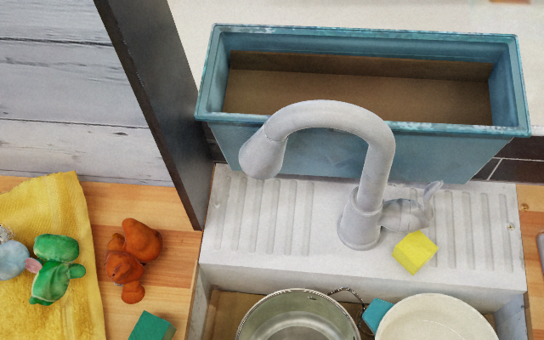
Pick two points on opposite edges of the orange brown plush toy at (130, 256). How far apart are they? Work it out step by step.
Actual span ≈ 6.6 cm
Edges: (119, 286), (143, 223)
Apparent span = √((143 − 119)² + (286 − 223)²) = 67 px
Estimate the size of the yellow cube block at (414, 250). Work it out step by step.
Actual span ≈ 3.8 cm
Edges: (401, 264), (427, 238)
Apparent span = √((427 − 401)² + (264 − 238)²) = 37 px
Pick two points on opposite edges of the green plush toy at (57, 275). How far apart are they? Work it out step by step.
Actual span ≈ 6.3 cm
Edges: (56, 300), (61, 235)
Apparent span = √((61 − 56)² + (300 − 235)²) = 65 px
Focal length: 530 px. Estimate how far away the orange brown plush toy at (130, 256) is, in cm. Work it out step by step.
Depth = focal length × actual span ÷ apparent span = 530 × 6.6 ÷ 67 = 52.2 cm
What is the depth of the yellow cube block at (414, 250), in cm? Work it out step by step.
Depth = focal length × actual span ÷ apparent span = 530 × 3.8 ÷ 37 = 54.4 cm
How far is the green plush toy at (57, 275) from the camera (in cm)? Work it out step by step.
Depth = focal length × actual span ÷ apparent span = 530 × 6.3 ÷ 65 = 51.4 cm
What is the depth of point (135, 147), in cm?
51.9
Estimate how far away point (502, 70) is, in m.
0.452
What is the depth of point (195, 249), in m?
0.554
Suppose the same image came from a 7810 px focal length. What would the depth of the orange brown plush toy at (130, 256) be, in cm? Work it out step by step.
Depth = focal length × actual span ÷ apparent span = 7810 × 6.6 ÷ 67 = 769.3 cm
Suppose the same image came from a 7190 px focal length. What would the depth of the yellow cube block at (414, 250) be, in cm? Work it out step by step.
Depth = focal length × actual span ÷ apparent span = 7190 × 3.8 ÷ 37 = 738.4 cm
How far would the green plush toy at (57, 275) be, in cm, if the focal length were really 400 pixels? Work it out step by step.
Depth = focal length × actual span ÷ apparent span = 400 × 6.3 ÷ 65 = 38.8 cm
